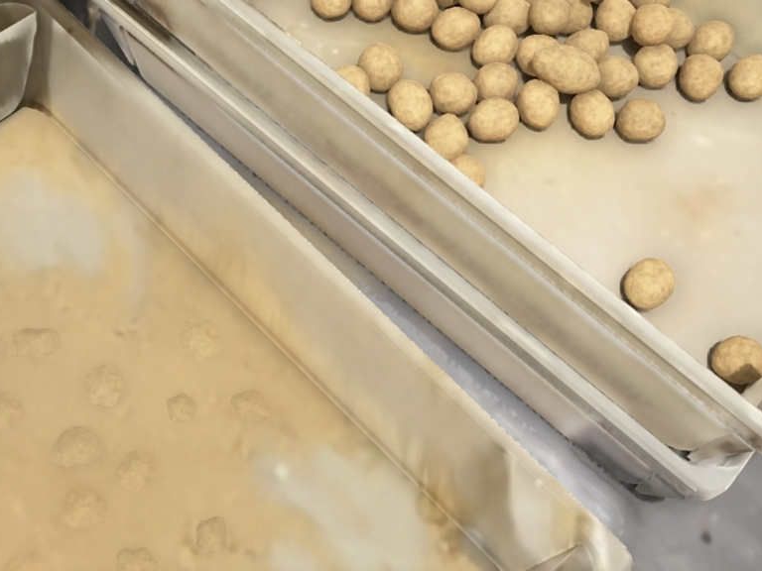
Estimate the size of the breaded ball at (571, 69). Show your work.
Physical size ≈ 4.0 cm
Endpoints: (533, 69), (598, 69)
Size in the image = 598 - 533 = 65 px
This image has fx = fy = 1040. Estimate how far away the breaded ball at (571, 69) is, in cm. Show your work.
Distance = focal length * physical size / size in the image = 1040 * 4.0 / 65 = 64.0 cm
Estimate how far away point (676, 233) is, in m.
0.639
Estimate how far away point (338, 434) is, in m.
0.632
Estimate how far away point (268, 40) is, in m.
0.551
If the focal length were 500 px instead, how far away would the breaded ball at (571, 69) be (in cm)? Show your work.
Distance = focal length * physical size / size in the image = 500 * 4.0 / 65 = 30.8 cm
